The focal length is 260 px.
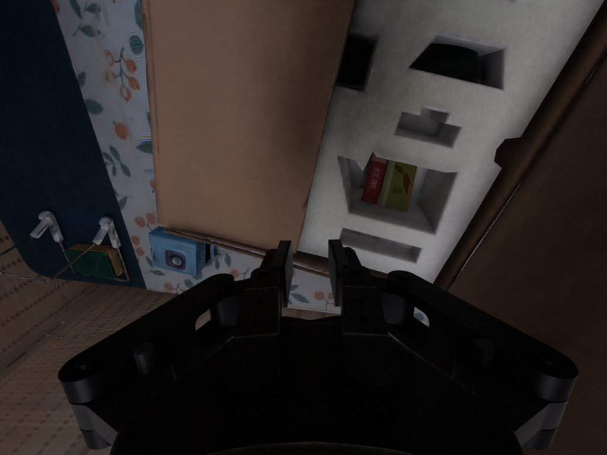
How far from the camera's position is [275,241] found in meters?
0.29

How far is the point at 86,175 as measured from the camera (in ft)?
1.66

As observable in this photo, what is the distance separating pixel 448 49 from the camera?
21.1cm

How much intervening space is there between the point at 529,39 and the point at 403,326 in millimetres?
220

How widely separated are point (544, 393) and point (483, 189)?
213mm

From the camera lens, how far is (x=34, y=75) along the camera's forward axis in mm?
432

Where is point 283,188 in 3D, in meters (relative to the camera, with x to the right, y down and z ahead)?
(-0.020, -0.038, 0.257)

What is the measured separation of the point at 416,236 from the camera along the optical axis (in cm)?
26.7

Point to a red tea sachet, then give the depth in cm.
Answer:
(368, 190), 30.3 cm

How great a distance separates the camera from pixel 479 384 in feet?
0.23

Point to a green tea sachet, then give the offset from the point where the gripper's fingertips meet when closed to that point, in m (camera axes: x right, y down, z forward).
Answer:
(389,192), offset (0.095, -0.058, 0.148)

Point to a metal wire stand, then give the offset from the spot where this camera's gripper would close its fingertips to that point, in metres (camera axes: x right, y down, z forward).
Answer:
(50, 216), offset (-0.534, -0.042, 0.400)

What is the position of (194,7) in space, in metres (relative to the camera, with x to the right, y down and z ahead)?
(-0.083, -0.167, 0.202)

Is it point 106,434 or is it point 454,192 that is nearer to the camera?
point 106,434

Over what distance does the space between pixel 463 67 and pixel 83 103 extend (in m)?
0.55

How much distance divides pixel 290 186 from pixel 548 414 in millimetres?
220

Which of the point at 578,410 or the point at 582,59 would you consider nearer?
the point at 578,410

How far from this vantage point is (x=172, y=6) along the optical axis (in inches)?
7.98

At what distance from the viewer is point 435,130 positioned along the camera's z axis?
10.39 inches

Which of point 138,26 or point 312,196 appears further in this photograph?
point 138,26
